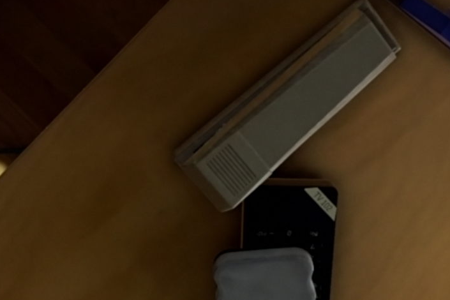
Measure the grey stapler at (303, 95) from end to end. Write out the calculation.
Physical span ≈ 13.6 cm
Endpoints: (196, 185), (387, 27)
Apparent span = √((387 - 196)² + (185 - 27)²) = 248 px
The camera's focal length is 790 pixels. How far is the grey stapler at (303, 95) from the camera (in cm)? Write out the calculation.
Distance from the camera = focal length · physical span / apparent span = 790 · 13.6 / 248 = 43.3 cm
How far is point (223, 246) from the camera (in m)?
0.48
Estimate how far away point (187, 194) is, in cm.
47.1
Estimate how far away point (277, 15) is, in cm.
43.9
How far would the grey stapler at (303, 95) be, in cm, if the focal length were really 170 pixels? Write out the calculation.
Distance from the camera = focal length · physical span / apparent span = 170 · 13.6 / 248 = 9.3 cm
